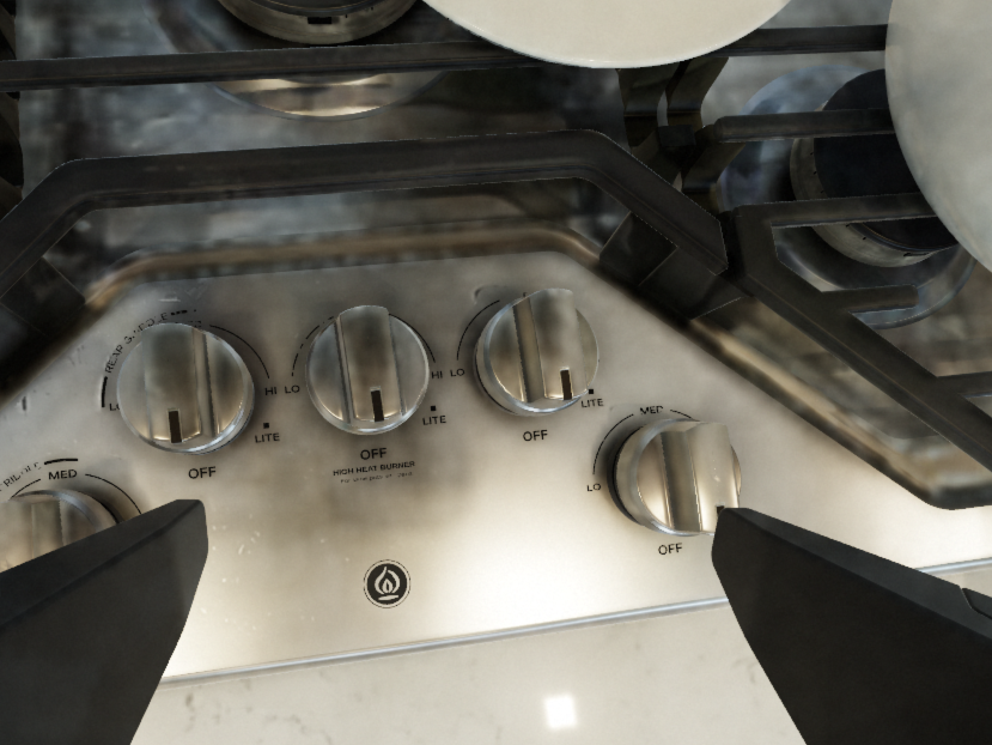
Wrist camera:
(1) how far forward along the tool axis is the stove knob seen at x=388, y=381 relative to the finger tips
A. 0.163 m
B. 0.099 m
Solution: B
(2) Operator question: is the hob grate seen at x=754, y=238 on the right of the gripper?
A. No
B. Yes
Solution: B
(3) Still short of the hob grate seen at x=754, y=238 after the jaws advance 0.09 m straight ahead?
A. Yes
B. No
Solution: A
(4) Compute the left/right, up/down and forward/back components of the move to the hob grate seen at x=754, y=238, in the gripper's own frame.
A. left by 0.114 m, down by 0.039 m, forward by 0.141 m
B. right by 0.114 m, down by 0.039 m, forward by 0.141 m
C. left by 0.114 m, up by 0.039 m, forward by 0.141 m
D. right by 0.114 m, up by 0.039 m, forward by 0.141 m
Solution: D
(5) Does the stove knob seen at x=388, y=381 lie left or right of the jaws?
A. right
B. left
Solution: B
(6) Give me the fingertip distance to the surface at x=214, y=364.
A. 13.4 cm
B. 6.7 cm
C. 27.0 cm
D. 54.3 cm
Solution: A
